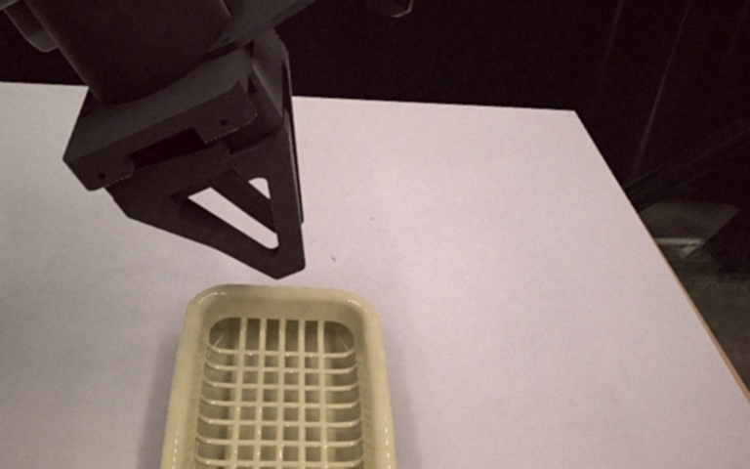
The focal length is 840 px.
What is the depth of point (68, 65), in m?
1.54
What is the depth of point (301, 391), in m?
0.36
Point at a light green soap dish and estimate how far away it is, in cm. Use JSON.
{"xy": [358, 312], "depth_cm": 37.7}
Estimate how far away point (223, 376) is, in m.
0.38
